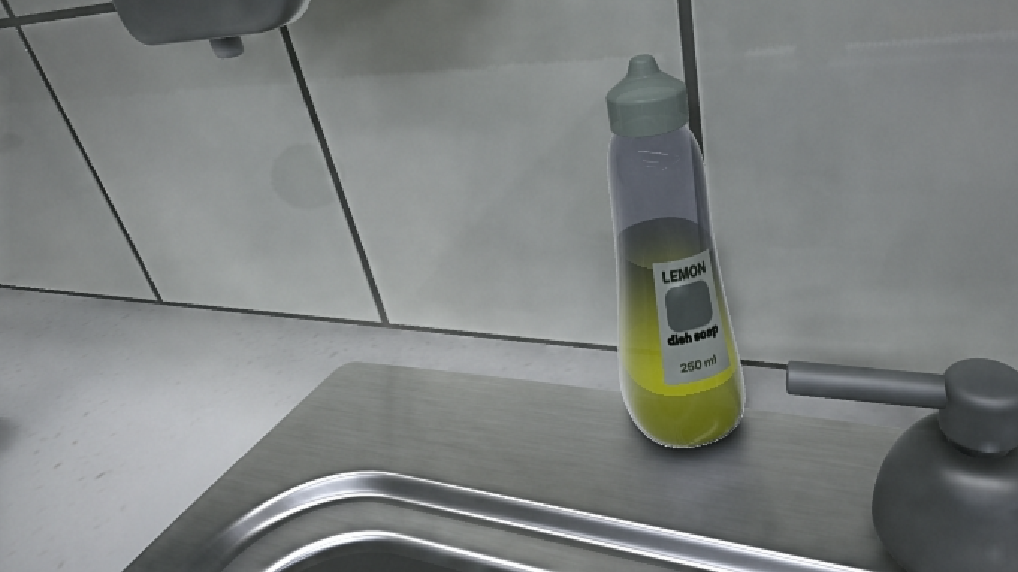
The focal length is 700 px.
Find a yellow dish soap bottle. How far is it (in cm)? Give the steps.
Position in the image: (671, 354)
Endpoints: (617, 295), (721, 280)
Size in the image = √((721 - 617)² + (295 - 280)²) = 105 px
True size ≈ 4.3 cm
Depth = focal length × true size / size in the image = 700 × 4.3 / 105 = 28.7 cm
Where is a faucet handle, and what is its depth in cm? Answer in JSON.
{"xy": [970, 400], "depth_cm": 20.8}
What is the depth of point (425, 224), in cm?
37.7
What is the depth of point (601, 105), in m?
0.304
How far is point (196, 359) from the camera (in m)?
0.437
